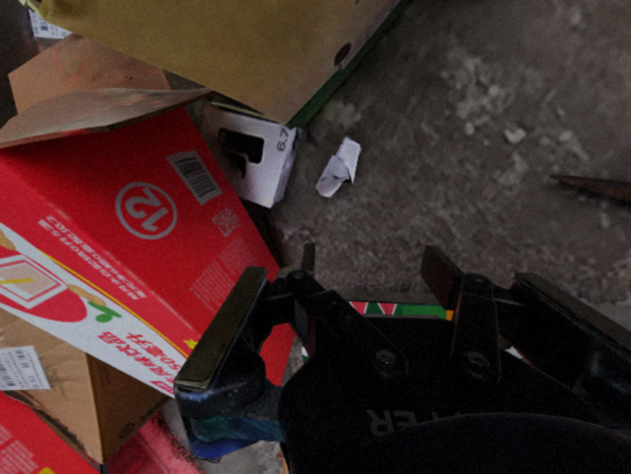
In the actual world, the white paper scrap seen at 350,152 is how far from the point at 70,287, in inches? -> The white paper scrap seen at 350,152 and the point at 70,287 sit about 11.5 inches from each other.
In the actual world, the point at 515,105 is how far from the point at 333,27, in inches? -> The point at 515,105 and the point at 333,27 sit about 8.8 inches from each other.
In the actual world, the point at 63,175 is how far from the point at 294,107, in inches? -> The point at 63,175 and the point at 294,107 sit about 7.7 inches from each other.
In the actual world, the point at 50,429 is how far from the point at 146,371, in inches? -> The point at 50,429 and the point at 146,371 sit about 9.0 inches from each other.
